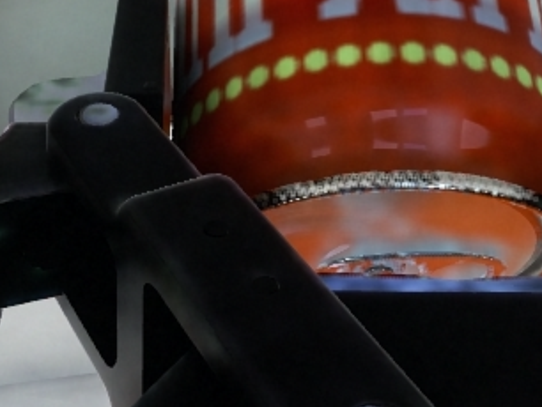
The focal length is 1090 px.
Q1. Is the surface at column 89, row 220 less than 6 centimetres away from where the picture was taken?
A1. No.

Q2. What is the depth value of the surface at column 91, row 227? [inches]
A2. 4.9

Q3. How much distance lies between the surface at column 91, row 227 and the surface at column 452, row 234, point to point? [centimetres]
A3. 4.7

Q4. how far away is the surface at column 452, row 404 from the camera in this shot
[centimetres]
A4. 9.3

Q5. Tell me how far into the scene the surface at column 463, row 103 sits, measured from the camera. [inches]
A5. 5.2

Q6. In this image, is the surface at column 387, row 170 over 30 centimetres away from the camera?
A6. No.

